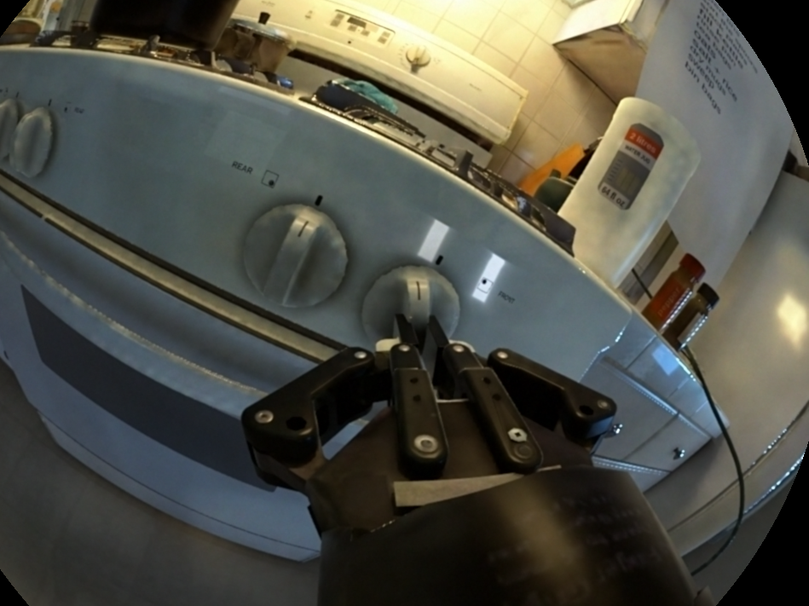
TCP lateral offset to the stove knob at x=43, y=164 (millimeters): 276 to the left
up-down alignment to the stove knob at x=43, y=164, tool frame (millimeters): 130 up
lens-to-stove knob at x=43, y=164 distance (millimeters): 129
